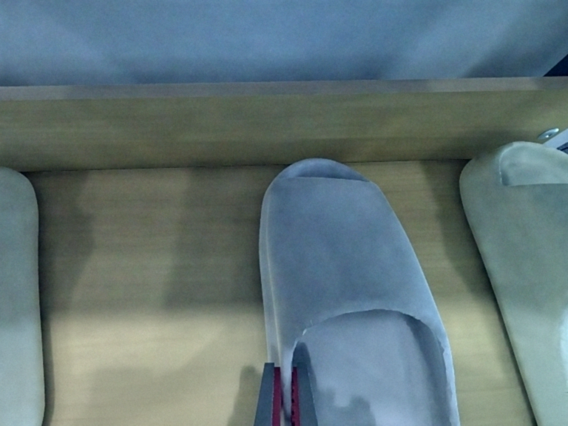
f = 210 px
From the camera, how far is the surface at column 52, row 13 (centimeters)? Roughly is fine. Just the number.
15
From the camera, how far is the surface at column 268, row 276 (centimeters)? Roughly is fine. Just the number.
13
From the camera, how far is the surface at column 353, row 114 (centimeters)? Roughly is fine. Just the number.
16
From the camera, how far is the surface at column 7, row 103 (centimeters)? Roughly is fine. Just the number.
14
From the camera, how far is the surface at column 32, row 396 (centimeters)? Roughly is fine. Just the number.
12
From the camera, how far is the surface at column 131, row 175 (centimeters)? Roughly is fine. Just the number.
21
